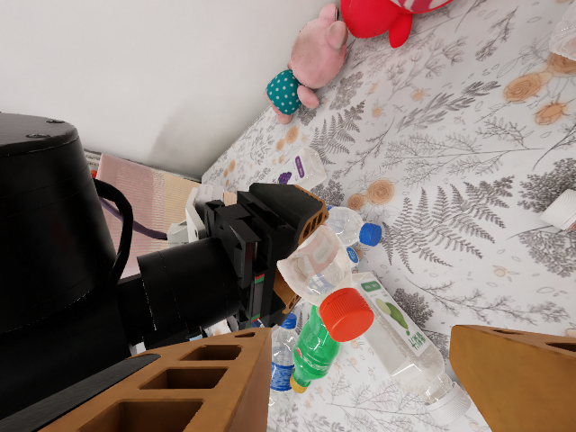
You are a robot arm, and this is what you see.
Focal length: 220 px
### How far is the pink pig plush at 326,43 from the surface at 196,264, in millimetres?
399 millimeters.

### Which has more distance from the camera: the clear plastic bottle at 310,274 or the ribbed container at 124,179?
The ribbed container.

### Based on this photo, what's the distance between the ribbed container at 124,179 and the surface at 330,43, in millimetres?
434 millimeters.

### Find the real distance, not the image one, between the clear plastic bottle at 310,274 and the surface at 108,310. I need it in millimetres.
109 millimeters.

